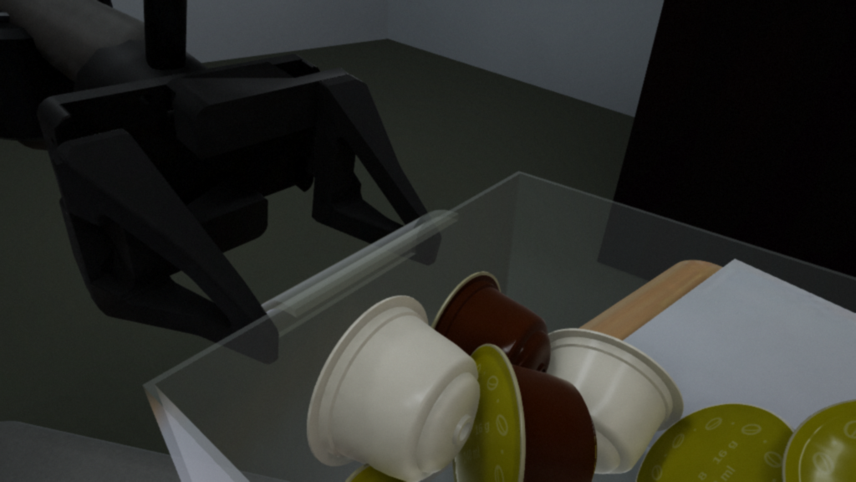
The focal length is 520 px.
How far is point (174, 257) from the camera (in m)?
0.148
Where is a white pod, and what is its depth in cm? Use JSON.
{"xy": [420, 382], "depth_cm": 13.9}
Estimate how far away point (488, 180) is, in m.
1.806
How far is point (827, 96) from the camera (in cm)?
96.3
